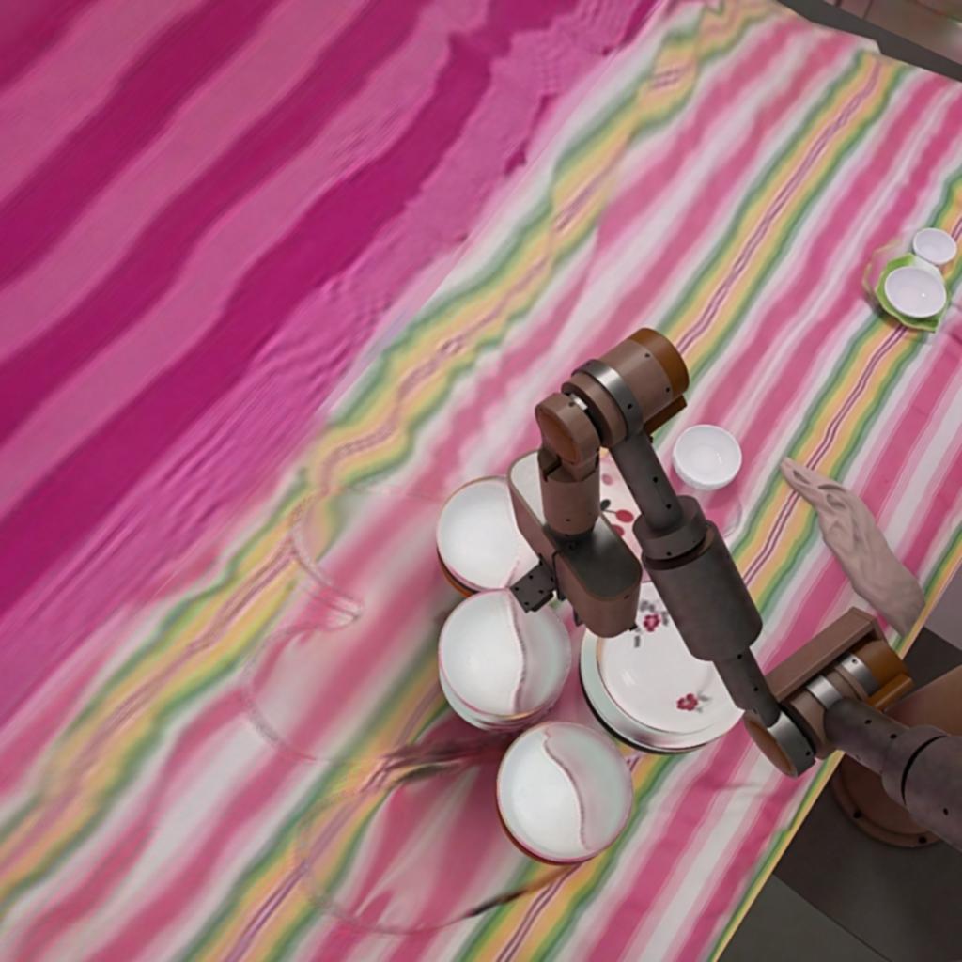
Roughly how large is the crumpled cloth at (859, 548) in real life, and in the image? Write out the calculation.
Actual size ≈ 21.5 cm
Edges: (805, 467), (912, 625)
Apparent size = √((912 - 805)² + (625 - 467)²) = 191 px
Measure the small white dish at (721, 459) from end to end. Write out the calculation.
Actual size ≈ 7.8 cm
Edges: (674, 454), (741, 454)
Apparent size = 741 - 674 = 67 px
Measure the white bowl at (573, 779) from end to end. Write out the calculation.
Actual size ≈ 12.9 cm
Edges: (514, 740), (615, 841)
Apparent size = √((615 - 514)² + (841 - 740)²) = 143 px
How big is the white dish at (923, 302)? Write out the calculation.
Actual size ≈ 7.7 cm
Edges: (884, 292), (946, 292)
Apparent size = 946 - 884 = 62 px
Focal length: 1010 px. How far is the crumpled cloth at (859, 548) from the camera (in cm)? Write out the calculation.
Distance from the camera = focal length · actual size / apparent size = 1010 · 21.5 / 191 = 113.7 cm
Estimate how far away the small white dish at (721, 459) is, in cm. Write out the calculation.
Distance from the camera = focal length · actual size / apparent size = 1010 · 7.8 / 67 = 117.6 cm
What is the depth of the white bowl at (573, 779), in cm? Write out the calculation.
Distance from the camera = focal length · actual size / apparent size = 1010 · 12.9 / 143 = 91.1 cm
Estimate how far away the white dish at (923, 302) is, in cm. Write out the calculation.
Distance from the camera = focal length · actual size / apparent size = 1010 · 7.7 / 62 = 125.4 cm
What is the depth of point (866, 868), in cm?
149.0
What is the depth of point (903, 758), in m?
0.69
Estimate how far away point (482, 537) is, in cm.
112.1
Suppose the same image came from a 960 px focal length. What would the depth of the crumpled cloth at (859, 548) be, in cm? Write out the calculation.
Distance from the camera = focal length · actual size / apparent size = 960 · 21.5 / 191 = 108.1 cm
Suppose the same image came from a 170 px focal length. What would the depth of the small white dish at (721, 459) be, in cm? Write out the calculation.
Distance from the camera = focal length · actual size / apparent size = 170 · 7.8 / 67 = 19.8 cm
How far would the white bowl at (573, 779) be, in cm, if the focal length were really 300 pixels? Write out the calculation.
Distance from the camera = focal length · actual size / apparent size = 300 · 12.9 / 143 = 27.1 cm
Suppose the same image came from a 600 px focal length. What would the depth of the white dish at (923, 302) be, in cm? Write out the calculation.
Distance from the camera = focal length · actual size / apparent size = 600 · 7.7 / 62 = 74.5 cm
